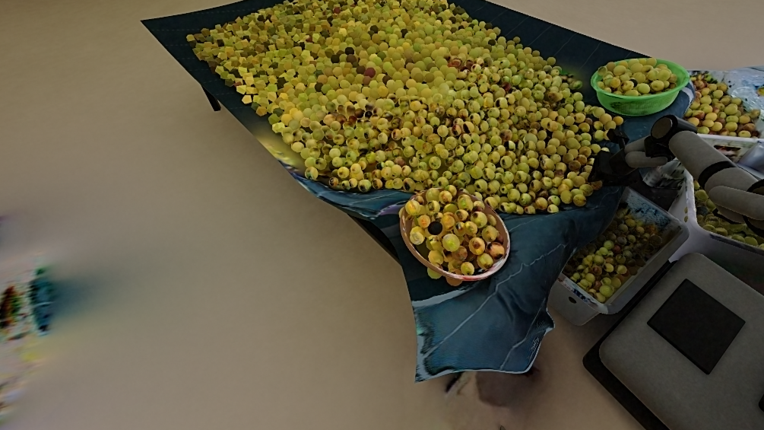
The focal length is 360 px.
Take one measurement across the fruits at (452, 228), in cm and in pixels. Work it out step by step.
Real size: about 21.3 cm
Opposite edges: (425, 193), (482, 268)
Apparent size = sqrt((482 - 425)^2 + (268 - 193)^2) = 94 px
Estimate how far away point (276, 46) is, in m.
1.42
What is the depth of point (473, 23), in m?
1.57
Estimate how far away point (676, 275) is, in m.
1.01
